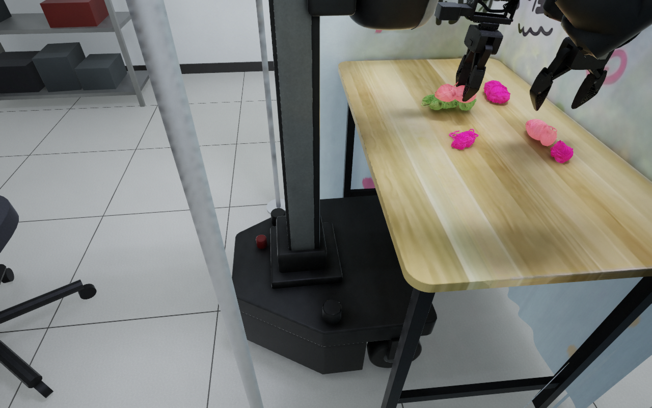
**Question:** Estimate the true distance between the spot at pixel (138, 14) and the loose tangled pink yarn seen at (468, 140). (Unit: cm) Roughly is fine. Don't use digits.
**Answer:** eighty centimetres

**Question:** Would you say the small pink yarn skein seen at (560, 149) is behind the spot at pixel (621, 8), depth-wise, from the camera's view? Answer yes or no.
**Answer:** yes

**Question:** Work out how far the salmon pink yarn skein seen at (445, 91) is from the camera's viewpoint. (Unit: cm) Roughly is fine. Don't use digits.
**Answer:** ninety-five centimetres

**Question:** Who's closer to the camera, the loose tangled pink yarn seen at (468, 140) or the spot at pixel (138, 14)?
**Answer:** the spot at pixel (138, 14)

